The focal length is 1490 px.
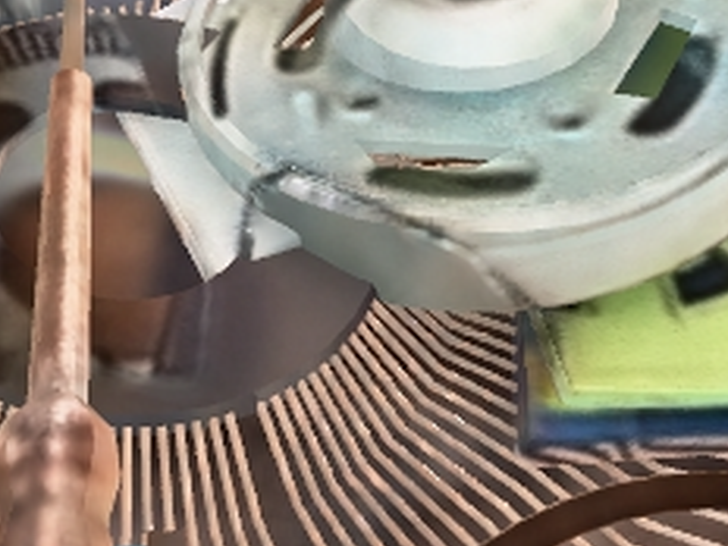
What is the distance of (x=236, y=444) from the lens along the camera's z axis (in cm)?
22.9

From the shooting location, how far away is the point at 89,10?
0.285 m

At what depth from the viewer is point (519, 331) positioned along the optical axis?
263 millimetres

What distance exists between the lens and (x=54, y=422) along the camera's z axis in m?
0.149

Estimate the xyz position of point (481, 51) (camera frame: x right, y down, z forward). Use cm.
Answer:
(2.0, -3.8, 26.0)

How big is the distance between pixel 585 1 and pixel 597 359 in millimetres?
64

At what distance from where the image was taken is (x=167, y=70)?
0.271 meters

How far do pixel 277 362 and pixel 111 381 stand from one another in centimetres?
2.7

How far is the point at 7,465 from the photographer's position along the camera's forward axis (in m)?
0.147

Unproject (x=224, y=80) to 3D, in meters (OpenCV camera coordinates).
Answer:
(-0.025, -0.035, 0.269)

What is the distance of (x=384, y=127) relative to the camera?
0.257 m

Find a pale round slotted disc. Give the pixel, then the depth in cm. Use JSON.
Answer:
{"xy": [531, 17], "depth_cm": 26.3}

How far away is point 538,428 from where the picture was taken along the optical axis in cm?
24.7
